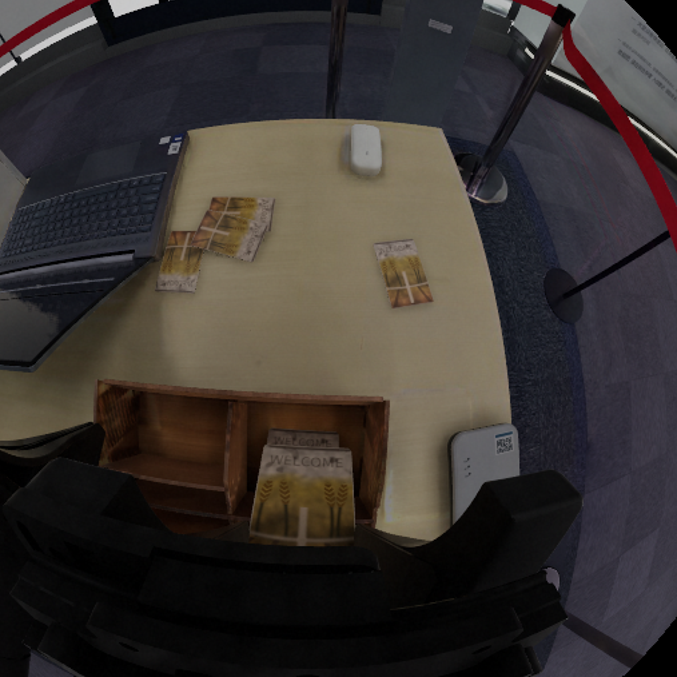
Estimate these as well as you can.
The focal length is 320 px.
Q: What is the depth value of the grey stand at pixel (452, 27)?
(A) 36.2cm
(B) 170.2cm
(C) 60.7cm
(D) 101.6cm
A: C
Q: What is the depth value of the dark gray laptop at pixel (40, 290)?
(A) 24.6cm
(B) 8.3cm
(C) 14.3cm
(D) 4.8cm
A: A
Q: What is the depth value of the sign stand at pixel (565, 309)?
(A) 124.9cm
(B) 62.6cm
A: A
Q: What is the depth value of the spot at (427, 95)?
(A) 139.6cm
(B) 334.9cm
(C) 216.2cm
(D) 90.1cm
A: D
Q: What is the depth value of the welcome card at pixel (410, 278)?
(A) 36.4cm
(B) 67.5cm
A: A
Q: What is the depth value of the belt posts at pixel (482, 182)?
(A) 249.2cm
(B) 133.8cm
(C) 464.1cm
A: B
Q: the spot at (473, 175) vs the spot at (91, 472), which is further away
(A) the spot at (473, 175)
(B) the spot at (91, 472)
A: A
